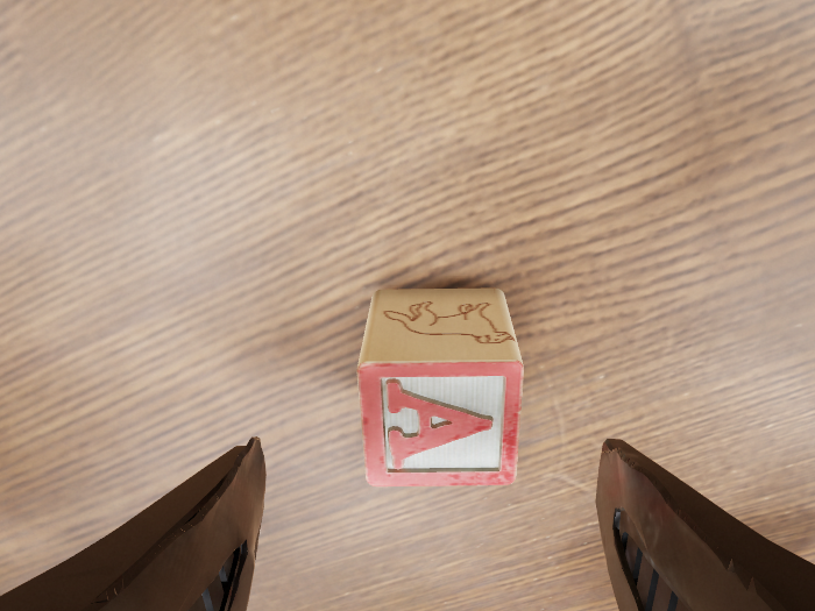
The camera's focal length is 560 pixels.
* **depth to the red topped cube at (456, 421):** 10.4 cm
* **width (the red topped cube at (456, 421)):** 3.0 cm
